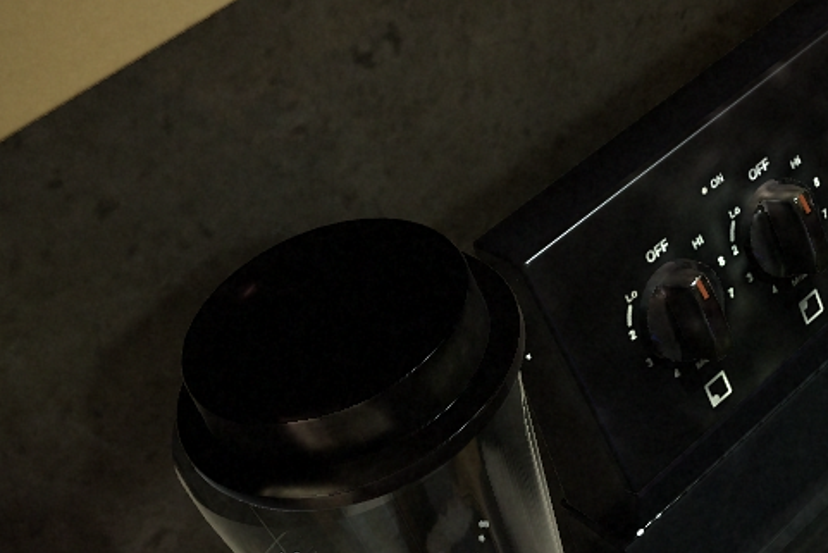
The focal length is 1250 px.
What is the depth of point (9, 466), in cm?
54.8
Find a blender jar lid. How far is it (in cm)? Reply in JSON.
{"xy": [355, 348], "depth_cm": 47.1}
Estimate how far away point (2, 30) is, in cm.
19.1
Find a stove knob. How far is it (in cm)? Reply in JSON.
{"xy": [780, 224], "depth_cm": 62.0}
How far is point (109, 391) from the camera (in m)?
0.565
